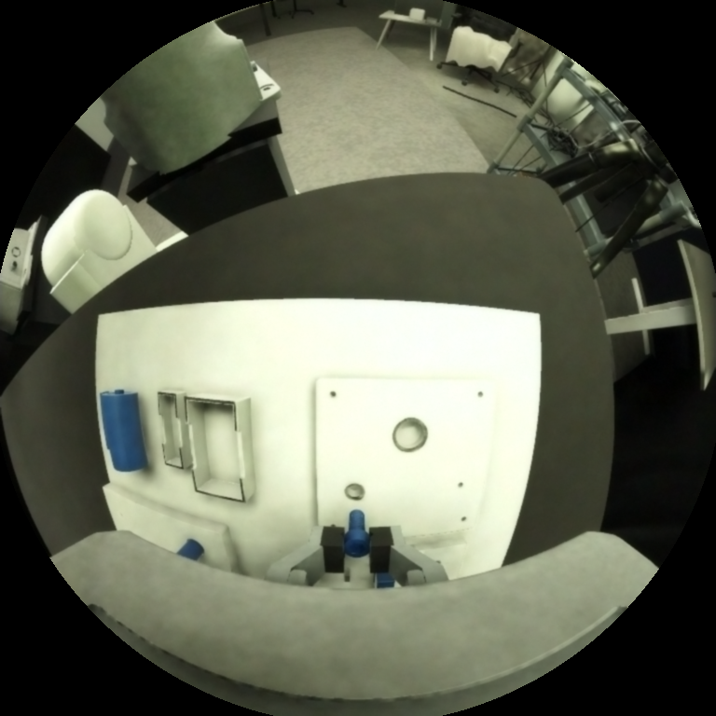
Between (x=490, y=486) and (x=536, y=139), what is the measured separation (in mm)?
1322

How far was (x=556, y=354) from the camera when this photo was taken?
160 mm

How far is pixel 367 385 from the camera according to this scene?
0.14m

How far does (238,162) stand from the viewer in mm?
173

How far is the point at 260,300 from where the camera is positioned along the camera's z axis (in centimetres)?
15.1

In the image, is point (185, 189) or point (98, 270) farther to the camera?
point (98, 270)

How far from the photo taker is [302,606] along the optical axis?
4.3 centimetres

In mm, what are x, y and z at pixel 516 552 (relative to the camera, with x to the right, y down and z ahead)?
(150, 185, 157)

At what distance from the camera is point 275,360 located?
0.15 meters

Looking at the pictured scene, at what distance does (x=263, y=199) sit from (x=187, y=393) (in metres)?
0.23

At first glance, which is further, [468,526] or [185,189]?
[185,189]

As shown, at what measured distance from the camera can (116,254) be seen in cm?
24.3

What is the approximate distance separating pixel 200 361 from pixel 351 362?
0.337 ft

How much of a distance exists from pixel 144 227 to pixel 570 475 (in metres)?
2.11

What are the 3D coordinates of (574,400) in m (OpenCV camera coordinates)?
(0.187, 0.037, 0.160)

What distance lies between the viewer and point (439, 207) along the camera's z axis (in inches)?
6.35

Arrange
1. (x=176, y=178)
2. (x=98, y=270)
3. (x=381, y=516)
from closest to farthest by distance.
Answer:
(x=381, y=516), (x=176, y=178), (x=98, y=270)
